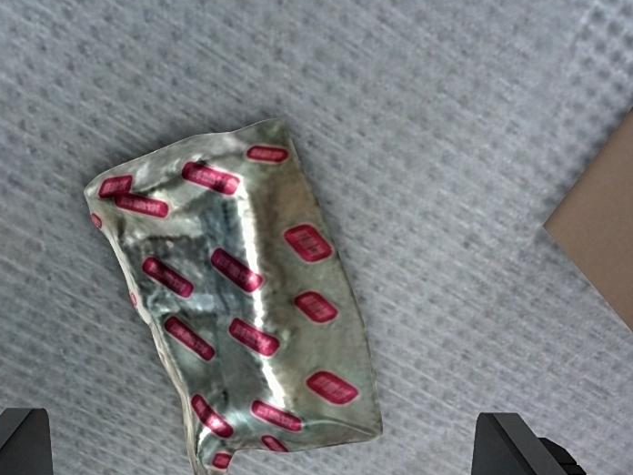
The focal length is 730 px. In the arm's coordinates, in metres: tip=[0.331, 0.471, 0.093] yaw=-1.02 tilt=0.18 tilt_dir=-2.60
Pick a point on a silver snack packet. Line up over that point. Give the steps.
Silver snack packet: at (226, 320)
Where the gripper would land: (268, 218)
Error right in the image ≈ -0.017 m
Error up in the image ≈ -0.041 m
Image right, in the arm's axes = (cos(yaw), sin(yaw)) = (cos(-1.02), sin(-1.02)) = (0.523, -0.852)
Image up, in the arm's axes = (-sin(yaw), cos(yaw)) = (0.852, 0.523)
Move = error right * image right + error up * image up = -0.017 * (0.523, -0.852) + (-0.041) * (0.852, 0.523) = (-0.044, -0.007) m
Target = tip + move = (0.331, 0.471) + (-0.044, -0.007) = (0.287, 0.464) m
Distance to move = sqrt((-0.044)^2 + (-0.007)^2) = 0.045 m
Lined up before moving (within 0.02 m)? 0.045 >= 0.02, so no
